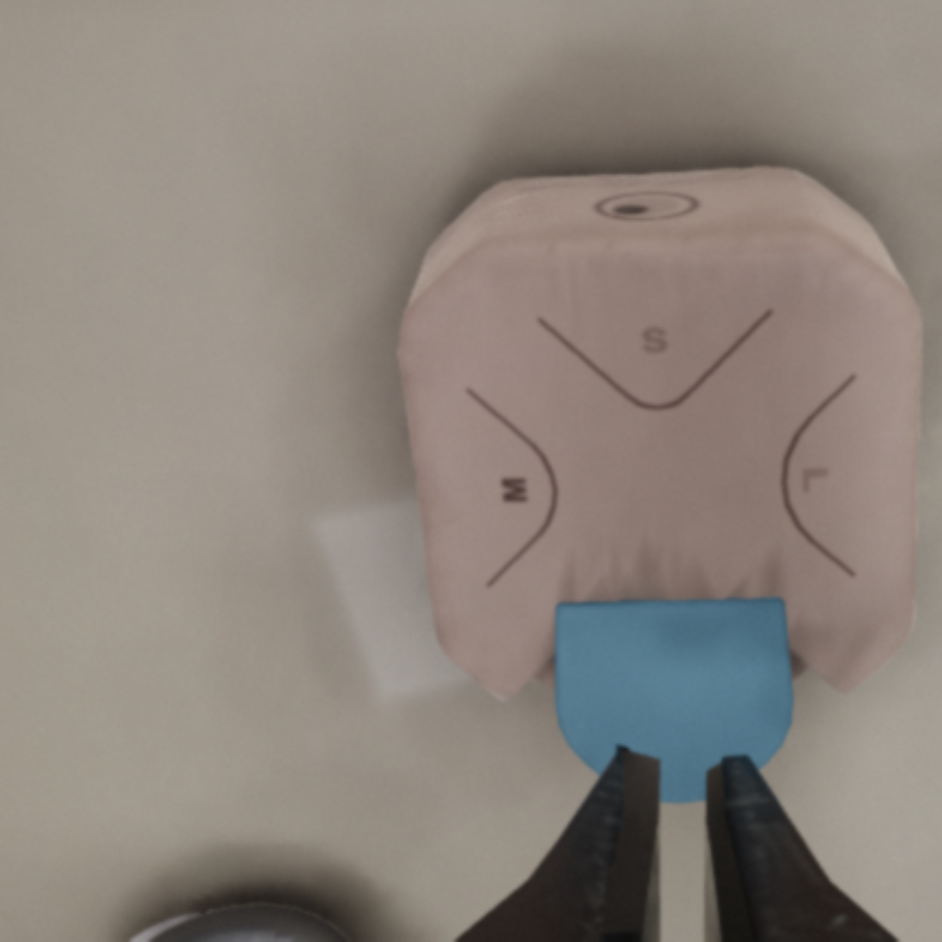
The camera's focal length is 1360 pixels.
How far left or right of the fingertips is the spot at (485, 631)?
A: 0.02 m left
B: 0.02 m right
A

how far do I still have to push forward to be even with the spot at (823, 332)
A: 0.04 m
B: 0.02 m
A

Should the end effector go left or right so it's aligned with the spot at (823, 332)?
A: left
B: right
B

Am I, at my fingertips, closer than 0.01 m to the spot at (746, 583)?
A: Yes
B: No
B

How far must the jaws travel forward to reach the level of the spot at (485, 631)?
A: 0.02 m
B: 0.01 m
A

